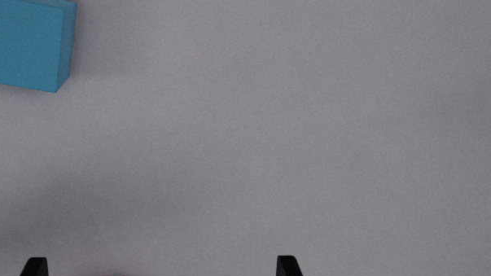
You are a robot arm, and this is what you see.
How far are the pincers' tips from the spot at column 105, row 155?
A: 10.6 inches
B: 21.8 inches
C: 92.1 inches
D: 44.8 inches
A
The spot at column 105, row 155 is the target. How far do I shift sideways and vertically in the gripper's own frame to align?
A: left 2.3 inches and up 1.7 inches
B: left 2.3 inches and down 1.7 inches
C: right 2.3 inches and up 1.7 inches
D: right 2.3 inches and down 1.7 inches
B
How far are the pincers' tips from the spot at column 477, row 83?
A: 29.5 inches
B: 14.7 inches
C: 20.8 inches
B
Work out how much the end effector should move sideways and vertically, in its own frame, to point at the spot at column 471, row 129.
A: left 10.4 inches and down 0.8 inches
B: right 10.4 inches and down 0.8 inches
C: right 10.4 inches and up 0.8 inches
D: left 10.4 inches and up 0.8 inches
B
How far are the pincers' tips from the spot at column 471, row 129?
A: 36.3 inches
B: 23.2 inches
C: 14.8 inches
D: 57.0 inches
C
